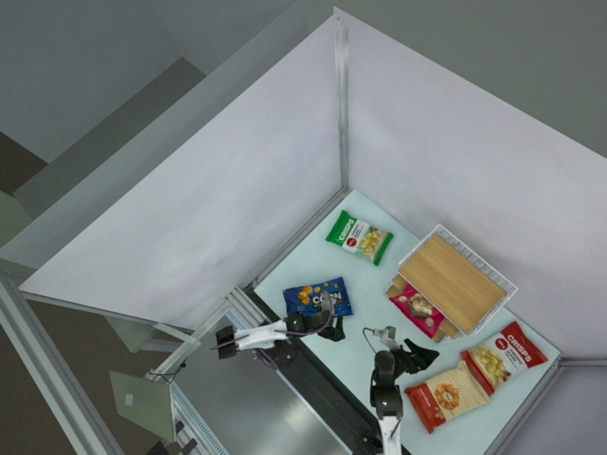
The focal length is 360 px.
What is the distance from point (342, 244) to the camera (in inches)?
65.36

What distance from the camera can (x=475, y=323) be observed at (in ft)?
3.699

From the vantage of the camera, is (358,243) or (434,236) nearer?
(434,236)

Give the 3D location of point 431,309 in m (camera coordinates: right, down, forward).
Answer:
(0.449, 0.288, 1.258)

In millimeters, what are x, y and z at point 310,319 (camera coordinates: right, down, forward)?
(26, 324, 1268)

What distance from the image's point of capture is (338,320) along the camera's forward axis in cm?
136.5

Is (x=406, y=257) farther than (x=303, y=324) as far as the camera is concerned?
No

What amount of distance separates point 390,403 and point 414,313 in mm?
355

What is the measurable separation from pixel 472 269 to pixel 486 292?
0.082 m

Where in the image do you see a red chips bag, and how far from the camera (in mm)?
(494, 372), 1393 mm

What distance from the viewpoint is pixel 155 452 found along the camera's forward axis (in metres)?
1.292

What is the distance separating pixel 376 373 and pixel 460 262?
46.3cm

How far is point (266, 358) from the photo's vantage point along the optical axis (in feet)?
5.125

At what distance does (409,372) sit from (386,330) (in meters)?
0.144

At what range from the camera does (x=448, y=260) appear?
3.963 feet

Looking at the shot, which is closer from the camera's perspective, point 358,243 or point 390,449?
point 390,449

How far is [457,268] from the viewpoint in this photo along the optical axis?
1.195m

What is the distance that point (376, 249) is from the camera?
163.2 cm

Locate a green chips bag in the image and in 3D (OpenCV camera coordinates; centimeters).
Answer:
[361, 242], at (26.9, 6.7, 165.0)

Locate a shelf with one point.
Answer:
(444, 276)
